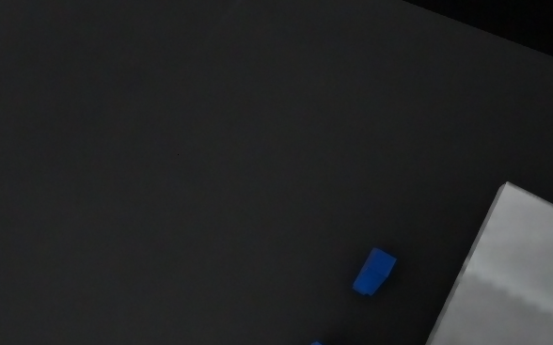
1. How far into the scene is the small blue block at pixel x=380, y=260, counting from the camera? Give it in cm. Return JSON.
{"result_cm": 16.1}
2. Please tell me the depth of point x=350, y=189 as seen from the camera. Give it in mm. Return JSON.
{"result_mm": 206}
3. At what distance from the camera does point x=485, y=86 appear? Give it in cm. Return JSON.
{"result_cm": 24.1}
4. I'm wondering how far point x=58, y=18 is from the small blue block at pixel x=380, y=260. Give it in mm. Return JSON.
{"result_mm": 246}
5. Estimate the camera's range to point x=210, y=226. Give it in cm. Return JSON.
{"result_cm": 19.2}
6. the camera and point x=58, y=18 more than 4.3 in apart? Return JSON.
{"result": true}
